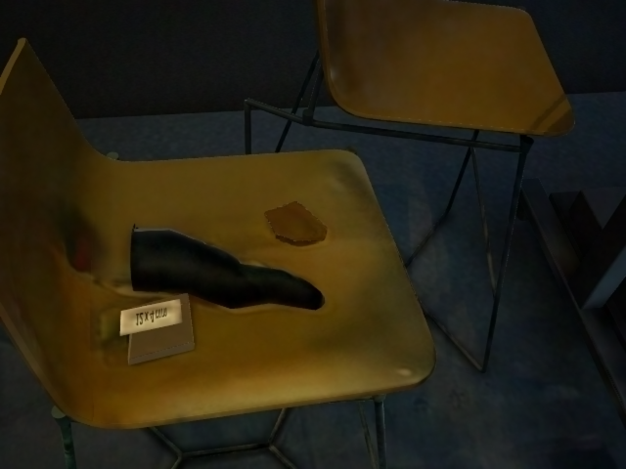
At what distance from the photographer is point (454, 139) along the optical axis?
106.3cm

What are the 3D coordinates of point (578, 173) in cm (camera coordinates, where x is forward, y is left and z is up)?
(204.8, -83.7, 19.3)

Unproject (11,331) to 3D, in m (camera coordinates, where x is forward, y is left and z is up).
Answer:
(0.545, 0.253, -0.082)

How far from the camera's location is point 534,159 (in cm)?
207.4

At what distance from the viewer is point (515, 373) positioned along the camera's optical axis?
158.2cm

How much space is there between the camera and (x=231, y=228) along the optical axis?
2.921ft

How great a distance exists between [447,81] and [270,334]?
1.926ft

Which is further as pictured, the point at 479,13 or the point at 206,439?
the point at 206,439

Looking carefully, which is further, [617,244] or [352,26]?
[617,244]

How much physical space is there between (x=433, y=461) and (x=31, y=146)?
108.9cm

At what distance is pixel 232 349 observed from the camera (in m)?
0.747

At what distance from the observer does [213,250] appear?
0.822 m

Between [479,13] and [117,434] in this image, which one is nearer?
[479,13]

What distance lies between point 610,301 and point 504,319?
257 millimetres

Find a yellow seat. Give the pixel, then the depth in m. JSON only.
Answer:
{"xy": [435, 73], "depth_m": 1.131}

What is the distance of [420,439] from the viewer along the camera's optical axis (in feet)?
4.791

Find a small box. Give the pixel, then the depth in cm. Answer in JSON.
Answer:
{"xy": [154, 322], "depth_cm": 74.4}

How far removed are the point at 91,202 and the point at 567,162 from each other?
5.429 ft

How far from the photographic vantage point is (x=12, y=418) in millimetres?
1424
